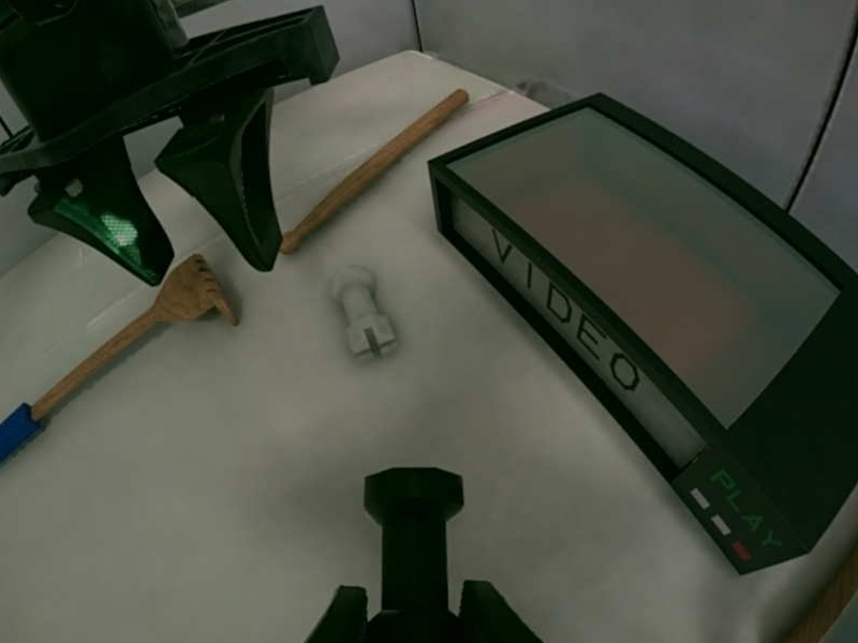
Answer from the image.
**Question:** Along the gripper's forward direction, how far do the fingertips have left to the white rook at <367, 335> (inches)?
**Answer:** roughly 5 in

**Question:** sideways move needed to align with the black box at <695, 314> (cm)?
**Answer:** right by 11 cm

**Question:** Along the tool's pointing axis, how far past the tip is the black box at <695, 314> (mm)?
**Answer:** roughly 71 mm

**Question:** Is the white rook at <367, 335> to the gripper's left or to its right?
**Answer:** left

